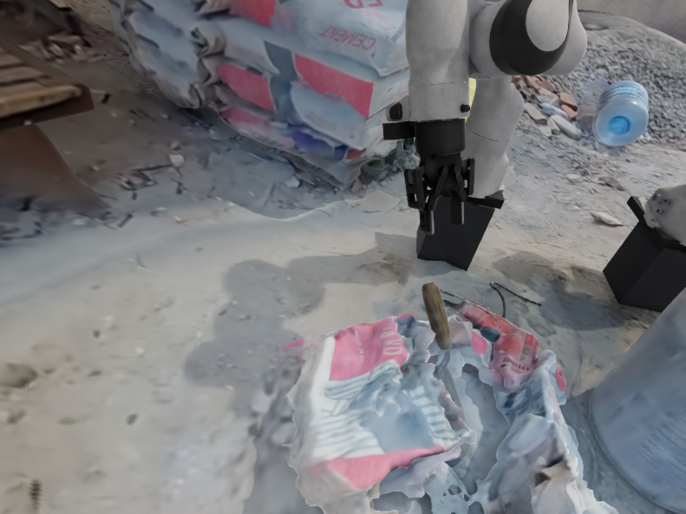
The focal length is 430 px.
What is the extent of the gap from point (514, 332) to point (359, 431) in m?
0.44

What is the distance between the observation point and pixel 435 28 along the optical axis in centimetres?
54.8

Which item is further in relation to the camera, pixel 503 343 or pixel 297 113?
pixel 297 113

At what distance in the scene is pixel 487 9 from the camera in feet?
1.83

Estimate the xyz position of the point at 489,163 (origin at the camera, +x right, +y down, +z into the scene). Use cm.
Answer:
(33.5, -21.3, 94.5)

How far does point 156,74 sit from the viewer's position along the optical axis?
156.3 centimetres

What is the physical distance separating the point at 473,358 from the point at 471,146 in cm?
46.4

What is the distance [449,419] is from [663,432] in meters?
0.35

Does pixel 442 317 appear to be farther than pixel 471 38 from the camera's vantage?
Yes

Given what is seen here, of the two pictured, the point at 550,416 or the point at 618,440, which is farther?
the point at 618,440

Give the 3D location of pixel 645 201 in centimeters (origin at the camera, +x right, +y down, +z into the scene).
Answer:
(84.7, -15.5, 111.9)

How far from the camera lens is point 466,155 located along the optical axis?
0.95m

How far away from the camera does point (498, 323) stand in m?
0.83

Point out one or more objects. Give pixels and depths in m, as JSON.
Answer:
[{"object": "crumpled cement bag", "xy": [388, 443], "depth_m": 0.567}]

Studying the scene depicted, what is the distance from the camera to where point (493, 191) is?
100.7 cm

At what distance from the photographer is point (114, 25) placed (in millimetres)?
1713

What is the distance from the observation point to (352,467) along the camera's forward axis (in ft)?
1.80

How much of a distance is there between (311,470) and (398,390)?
15.2cm
